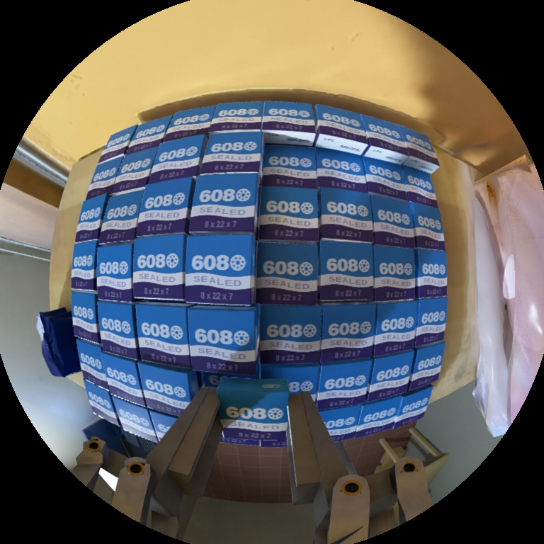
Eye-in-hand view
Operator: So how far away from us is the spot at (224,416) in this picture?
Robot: 8.0 cm
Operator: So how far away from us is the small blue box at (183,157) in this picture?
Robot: 10.0 cm
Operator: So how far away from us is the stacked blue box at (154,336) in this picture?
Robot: 9.3 cm
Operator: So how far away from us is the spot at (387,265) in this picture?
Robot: 11.1 cm
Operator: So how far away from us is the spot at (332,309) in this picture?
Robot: 10.9 cm
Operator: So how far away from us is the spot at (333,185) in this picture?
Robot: 11.5 cm
